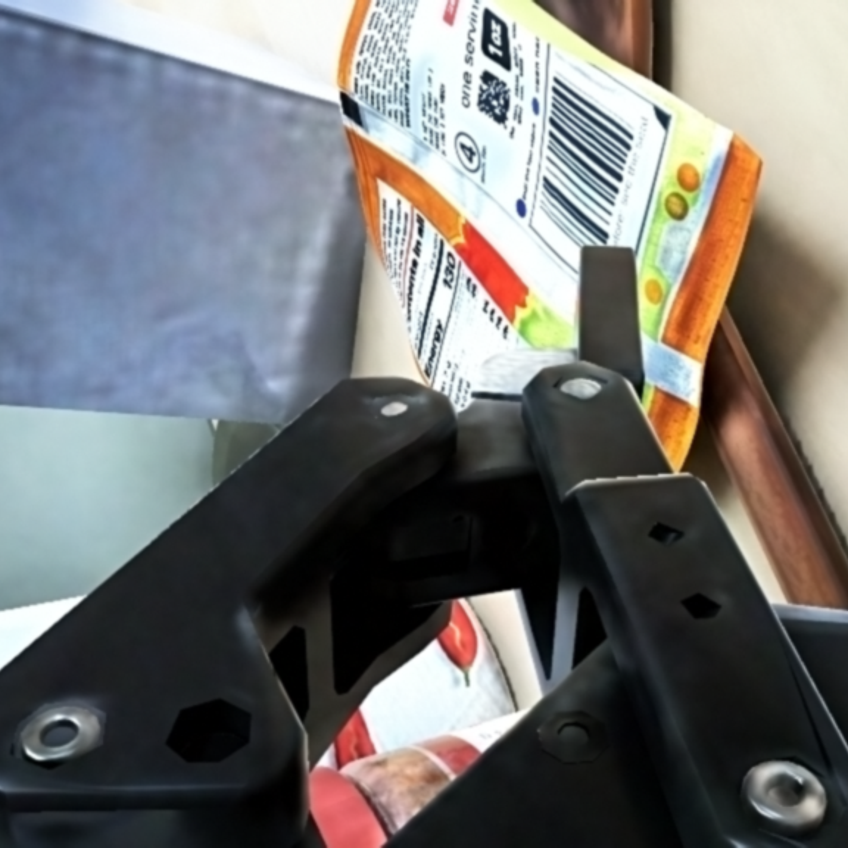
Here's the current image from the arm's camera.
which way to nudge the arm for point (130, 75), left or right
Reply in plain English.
Left, as far as I can tell.

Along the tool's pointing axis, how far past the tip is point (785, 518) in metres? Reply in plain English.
Approximately 0.048 m.

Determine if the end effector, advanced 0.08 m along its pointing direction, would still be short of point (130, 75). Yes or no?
yes

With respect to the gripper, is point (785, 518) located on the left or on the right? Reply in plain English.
For point (785, 518), it's right.

